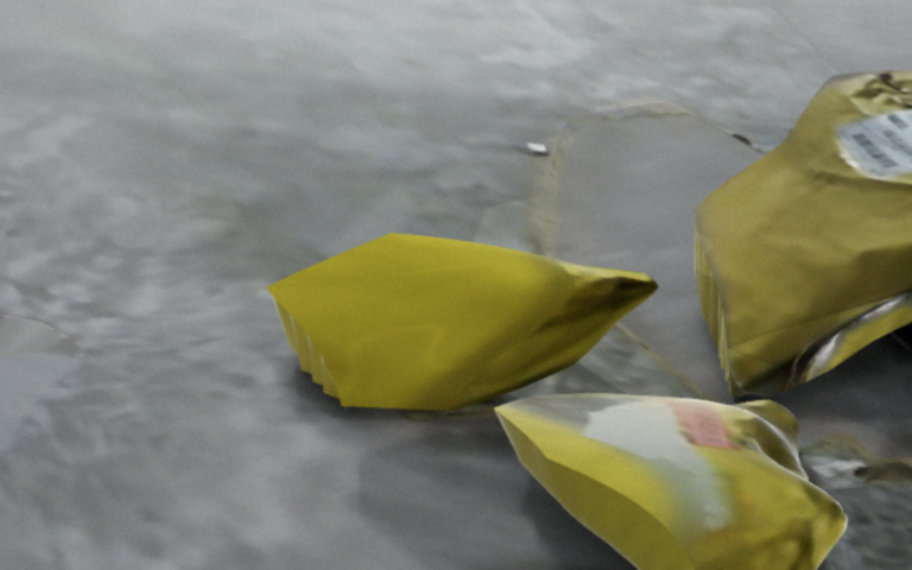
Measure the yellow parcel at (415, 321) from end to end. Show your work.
Physical span ≈ 28.9 cm
Edges: (280, 318), (613, 326)
Span in pixels = √((613 − 280)² + (326 − 318)²) = 333 px
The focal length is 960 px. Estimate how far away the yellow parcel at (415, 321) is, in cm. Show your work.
Depth = focal length × physical span ÷ span in pixels = 960 × 28.9 ÷ 333 = 83.3 cm
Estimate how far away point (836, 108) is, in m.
0.962
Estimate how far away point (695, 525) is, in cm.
60.6
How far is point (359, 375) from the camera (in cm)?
80.1
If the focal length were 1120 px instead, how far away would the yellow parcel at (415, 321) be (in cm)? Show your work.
Depth = focal length × physical span ÷ span in pixels = 1120 × 28.9 ÷ 333 = 97.2 cm
